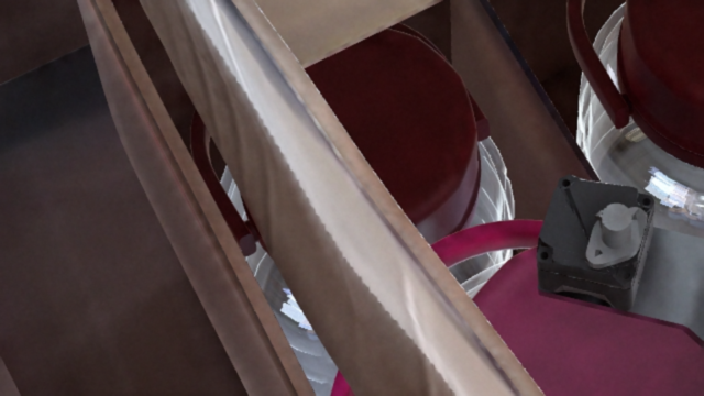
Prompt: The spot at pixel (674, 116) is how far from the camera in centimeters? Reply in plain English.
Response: The spot at pixel (674, 116) has a depth from the camera of 81.0 cm.

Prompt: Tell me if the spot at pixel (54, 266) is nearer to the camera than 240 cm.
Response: yes

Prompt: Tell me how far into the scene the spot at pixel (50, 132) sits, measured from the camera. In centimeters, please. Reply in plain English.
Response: In this image, the depth of the spot at pixel (50, 132) is roughly 102.3 cm.

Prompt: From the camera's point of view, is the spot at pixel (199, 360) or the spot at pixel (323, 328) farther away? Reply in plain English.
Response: Of the spot at pixel (323, 328) and the spot at pixel (199, 360), the one with the larger depth is the spot at pixel (199, 360).

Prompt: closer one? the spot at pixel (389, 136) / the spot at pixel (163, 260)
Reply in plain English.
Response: In this photo, of the spot at pixel (389, 136) and the spot at pixel (163, 260), the one closer to the camera is the spot at pixel (389, 136).

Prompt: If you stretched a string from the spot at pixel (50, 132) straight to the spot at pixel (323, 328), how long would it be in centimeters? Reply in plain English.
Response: The spot at pixel (323, 328) lies at a distance from the spot at pixel (50, 132) of about 50.8 cm.

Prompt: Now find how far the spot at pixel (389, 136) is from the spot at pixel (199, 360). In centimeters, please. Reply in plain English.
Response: In the real scene, the spot at pixel (199, 360) and the spot at pixel (389, 136) are separated by 21.7 cm, point to point.

